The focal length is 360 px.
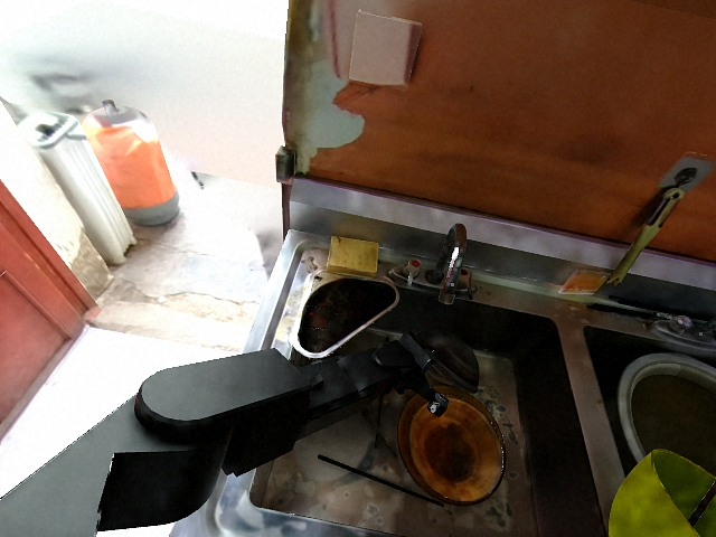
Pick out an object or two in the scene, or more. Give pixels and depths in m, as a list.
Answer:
- curved tap spout (453, 235): 0.604 m
- yellow sponge (359, 262): 0.709 m
- rounded triangular basin (313, 283): 0.690 m
- amber brown plate (448, 459): 0.666 m
- yellow-green vegetable peeler (637, 248): 0.656 m

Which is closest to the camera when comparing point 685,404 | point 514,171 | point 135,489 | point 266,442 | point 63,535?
point 63,535

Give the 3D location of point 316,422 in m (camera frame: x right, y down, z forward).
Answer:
(-0.051, 0.188, 0.440)

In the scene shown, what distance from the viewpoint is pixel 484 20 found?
466 mm

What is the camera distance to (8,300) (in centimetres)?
104.9

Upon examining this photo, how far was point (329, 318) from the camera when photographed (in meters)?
0.661

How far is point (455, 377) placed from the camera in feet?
2.278

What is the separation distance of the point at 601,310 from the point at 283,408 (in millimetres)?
700

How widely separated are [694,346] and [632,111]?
1.688ft

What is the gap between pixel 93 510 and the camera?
23.3cm

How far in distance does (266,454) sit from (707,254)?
873 millimetres

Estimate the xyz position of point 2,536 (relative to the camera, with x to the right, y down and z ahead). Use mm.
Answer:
(-203, 153, 205)

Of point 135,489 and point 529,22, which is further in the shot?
point 529,22

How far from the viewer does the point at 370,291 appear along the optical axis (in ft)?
2.381

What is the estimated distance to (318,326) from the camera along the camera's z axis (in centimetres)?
65.2

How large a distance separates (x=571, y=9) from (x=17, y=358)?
1605 millimetres

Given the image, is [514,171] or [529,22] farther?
[514,171]

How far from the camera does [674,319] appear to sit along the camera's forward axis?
0.708 meters
